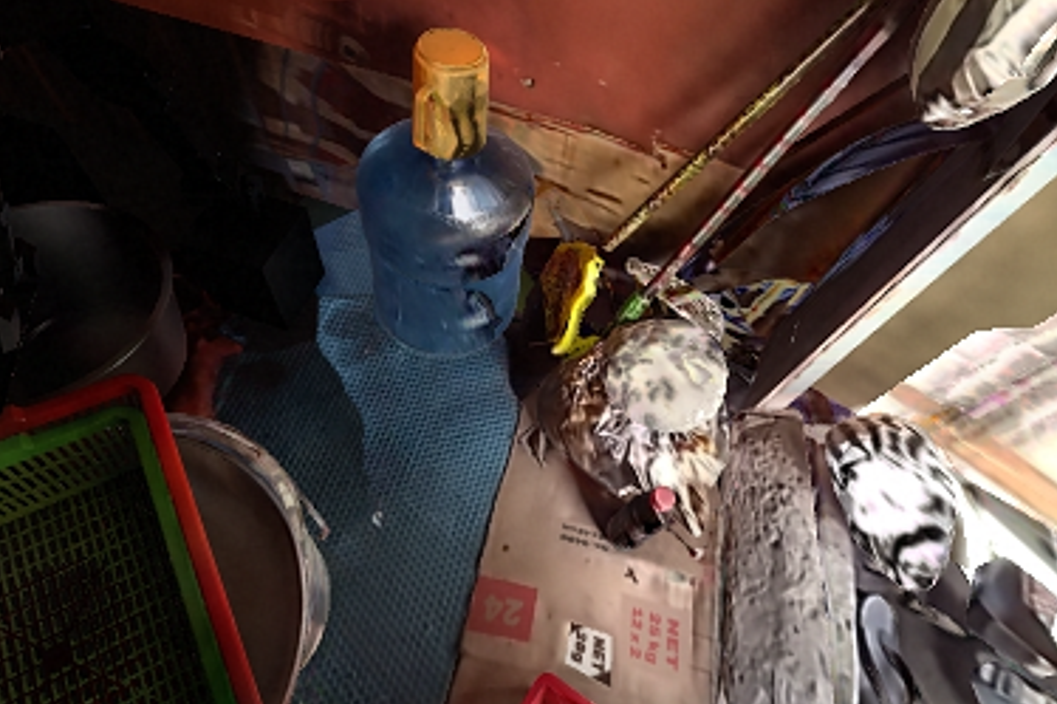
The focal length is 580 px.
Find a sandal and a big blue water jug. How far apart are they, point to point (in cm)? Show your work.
Sandal: pixel (894, 677), depth ≈ 85.7 cm
Big blue water jug: pixel (425, 238), depth ≈ 78.0 cm
Difference in the image plane ≈ 93.2 cm
Depth difference = 85.7 - 78.0 = 7.7 cm
Total distance = √(difference in the image plane² + depth difference²) = √(93.2² + 7.7²) = 93.5 cm
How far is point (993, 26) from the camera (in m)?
0.437
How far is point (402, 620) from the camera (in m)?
0.831
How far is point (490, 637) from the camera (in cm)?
83.0
